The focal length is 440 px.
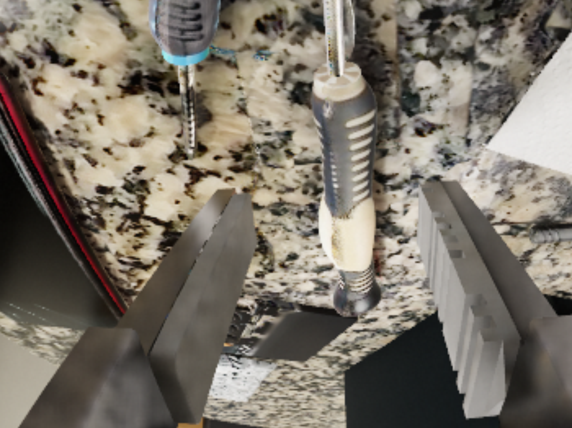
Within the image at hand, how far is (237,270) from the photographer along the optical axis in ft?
0.23

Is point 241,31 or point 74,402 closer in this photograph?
point 74,402

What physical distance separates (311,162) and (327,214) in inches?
0.55

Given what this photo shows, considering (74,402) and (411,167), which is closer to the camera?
(74,402)

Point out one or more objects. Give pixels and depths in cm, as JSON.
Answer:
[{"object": "small grey screwdriver", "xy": [549, 237], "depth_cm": 12.1}]

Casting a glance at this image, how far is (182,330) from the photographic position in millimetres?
46

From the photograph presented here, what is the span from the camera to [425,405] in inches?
6.73

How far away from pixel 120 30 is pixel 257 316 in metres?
0.13

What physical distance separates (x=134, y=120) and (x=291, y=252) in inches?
2.73

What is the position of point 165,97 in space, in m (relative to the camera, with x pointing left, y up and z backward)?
(0.027, 0.026, -0.094)

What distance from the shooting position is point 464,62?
8.1 centimetres

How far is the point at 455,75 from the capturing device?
0.08 m

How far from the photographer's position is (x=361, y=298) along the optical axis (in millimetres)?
143

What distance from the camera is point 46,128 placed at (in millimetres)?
102

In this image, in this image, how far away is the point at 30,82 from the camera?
0.09 m

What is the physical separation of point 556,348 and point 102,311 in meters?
0.18

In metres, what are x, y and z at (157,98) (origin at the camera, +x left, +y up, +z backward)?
(0.029, 0.026, -0.094)

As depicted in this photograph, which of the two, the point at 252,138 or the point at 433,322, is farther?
the point at 433,322
